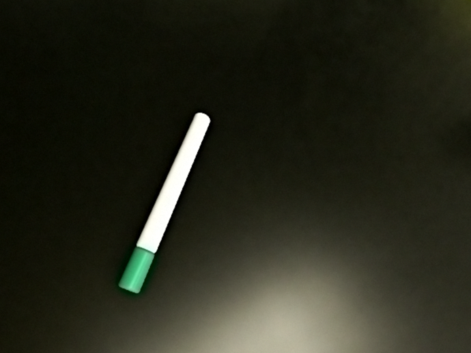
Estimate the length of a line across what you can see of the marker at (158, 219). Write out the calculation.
Actual span ≈ 15.3 cm
Opposite edges: (127, 289), (206, 115)
Span in pixels = √((206 - 127)² + (289 - 115)²) = 191 px
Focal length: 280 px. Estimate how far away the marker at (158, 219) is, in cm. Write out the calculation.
Depth = focal length × actual span / span in pixels = 280 × 15.3 / 191 = 22.4 cm
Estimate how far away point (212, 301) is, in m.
0.204
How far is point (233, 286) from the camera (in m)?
0.210
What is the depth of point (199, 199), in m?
0.236
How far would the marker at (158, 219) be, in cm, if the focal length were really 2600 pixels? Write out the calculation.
Depth = focal length × actual span / span in pixels = 2600 × 15.3 / 191 = 208.3 cm
